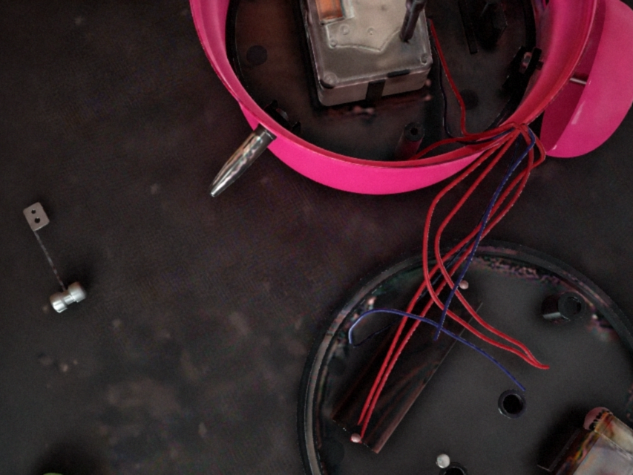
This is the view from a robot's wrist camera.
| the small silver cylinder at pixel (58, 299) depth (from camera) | 0.25 meters |
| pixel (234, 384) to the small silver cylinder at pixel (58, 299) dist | 0.07 meters |
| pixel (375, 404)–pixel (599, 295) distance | 0.09 meters |
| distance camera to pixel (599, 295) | 0.25 meters |
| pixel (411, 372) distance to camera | 0.23 meters |
